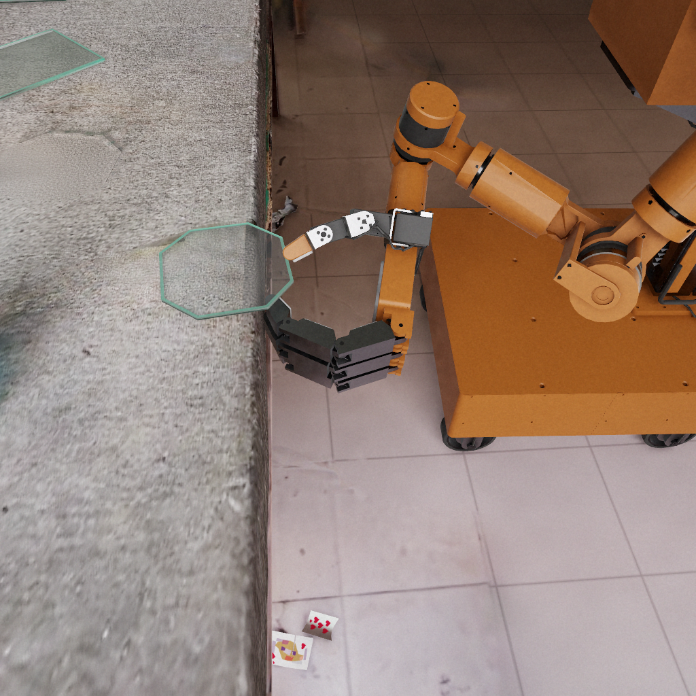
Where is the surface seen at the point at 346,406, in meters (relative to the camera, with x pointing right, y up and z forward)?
(-0.003, -0.146, 1.512)

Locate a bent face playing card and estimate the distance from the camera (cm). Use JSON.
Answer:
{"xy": [281, 655], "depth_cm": 114.2}

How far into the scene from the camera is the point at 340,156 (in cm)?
221.1

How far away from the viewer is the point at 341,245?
6.236ft

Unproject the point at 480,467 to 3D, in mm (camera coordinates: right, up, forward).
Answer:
(309, -277, 1415)

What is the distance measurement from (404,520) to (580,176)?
1.484 m

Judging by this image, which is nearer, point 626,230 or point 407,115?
point 626,230

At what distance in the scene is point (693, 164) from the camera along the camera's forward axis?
62.9 centimetres

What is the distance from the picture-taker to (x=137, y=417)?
1.829 ft

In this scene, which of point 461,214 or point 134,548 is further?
point 461,214

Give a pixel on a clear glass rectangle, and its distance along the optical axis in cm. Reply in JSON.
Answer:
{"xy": [59, 50], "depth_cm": 99.9}

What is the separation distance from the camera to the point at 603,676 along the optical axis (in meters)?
1.140

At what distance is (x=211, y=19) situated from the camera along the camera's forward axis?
3.627 feet

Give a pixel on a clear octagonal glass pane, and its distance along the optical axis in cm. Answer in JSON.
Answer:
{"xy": [236, 253], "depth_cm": 69.9}

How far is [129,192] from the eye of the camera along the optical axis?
0.771 meters

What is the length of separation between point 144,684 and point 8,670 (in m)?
0.096

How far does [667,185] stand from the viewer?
65.1 cm

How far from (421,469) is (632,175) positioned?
4.814ft

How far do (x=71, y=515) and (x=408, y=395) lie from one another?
111.1 cm

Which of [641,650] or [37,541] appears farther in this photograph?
[641,650]
